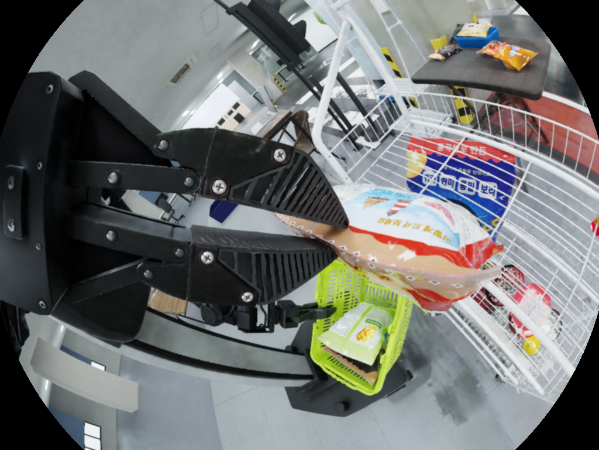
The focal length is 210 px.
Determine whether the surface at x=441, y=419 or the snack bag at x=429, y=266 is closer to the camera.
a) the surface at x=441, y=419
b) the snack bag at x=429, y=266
b) the snack bag at x=429, y=266

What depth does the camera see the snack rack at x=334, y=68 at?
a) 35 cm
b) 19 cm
a) 35 cm

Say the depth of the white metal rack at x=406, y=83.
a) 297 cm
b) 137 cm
b) 137 cm

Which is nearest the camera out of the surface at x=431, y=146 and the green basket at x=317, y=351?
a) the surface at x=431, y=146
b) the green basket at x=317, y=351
a) the surface at x=431, y=146

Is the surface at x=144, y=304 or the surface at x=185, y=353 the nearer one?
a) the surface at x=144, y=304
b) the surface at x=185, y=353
a) the surface at x=144, y=304

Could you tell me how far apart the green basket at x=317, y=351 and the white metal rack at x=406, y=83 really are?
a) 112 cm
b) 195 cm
b) 195 cm

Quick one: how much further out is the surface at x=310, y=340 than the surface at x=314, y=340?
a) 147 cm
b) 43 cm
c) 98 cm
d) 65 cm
b) 43 cm

